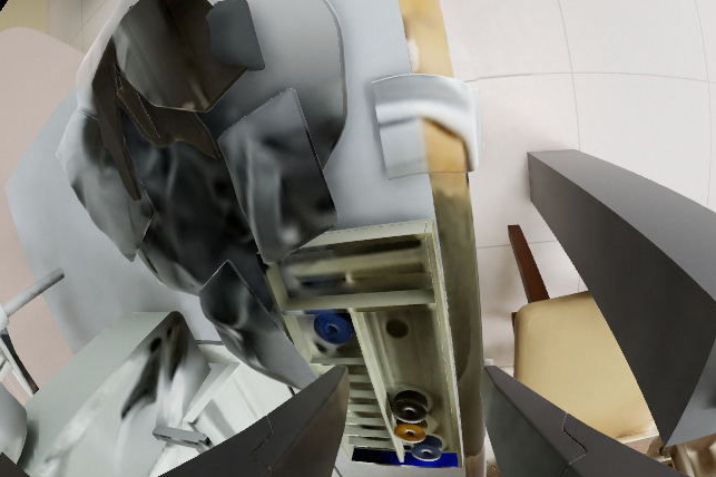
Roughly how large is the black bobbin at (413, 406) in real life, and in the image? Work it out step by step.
Real span ≈ 1.9 cm
Endpoints: (394, 404), (426, 408)
Span in pixels = √((426 - 394)² + (408 - 404)²) = 32 px
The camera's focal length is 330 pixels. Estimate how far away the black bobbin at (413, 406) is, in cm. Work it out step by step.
Distance = focal length · real span / span in pixels = 330 · 1.9 / 32 = 19.6 cm
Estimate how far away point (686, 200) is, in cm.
31.8
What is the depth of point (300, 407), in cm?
7.2
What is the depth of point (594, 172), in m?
0.506
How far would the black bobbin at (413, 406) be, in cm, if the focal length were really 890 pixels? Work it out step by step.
Distance = focal length · real span / span in pixels = 890 · 1.9 / 32 = 52.8 cm
